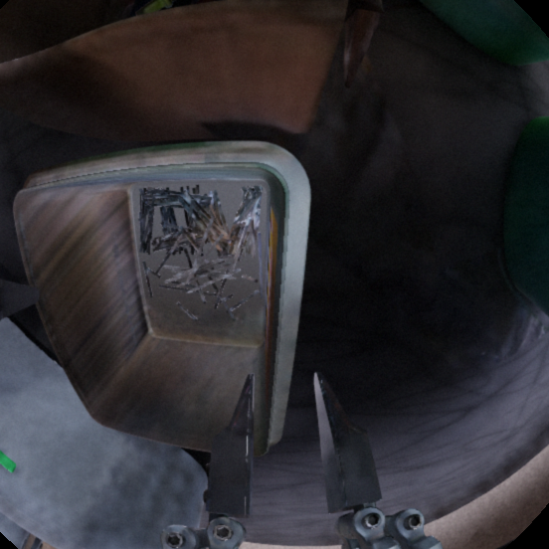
Question: What is the direct line distance between the spot at x=219, y=211 and the translucent plastic container at x=180, y=397 in metres? Tell me briefly.
Answer: My estimate is 0.162 metres.

Question: Checking: how far is the translucent plastic container at x=180, y=397 from my camera right now in metres? Tell me briefly.
Answer: Roughly 0.191 metres from the viewpoint.

Question: Say the depth of the spot at x=211, y=275. I need it in metres. Tell me briefly.
Answer: Somewhere near 0.220 metres.

Question: I need to know: is the spot at x=234, y=103 nearer the camera than the spot at x=219, y=211 is?
Answer: Yes

Question: Relative to the camera, is the spot at x=55, y=119 nearer than the spot at x=181, y=245?
Answer: Yes

Question: Let me know the depth of the spot at x=159, y=517. I need it in metres. Tell me briefly.
Answer: It's about 0.136 metres away.

Question: What's the camera depth reading for the spot at x=543, y=213 in metres? Tell me briefly.
Answer: Around 0.141 metres.

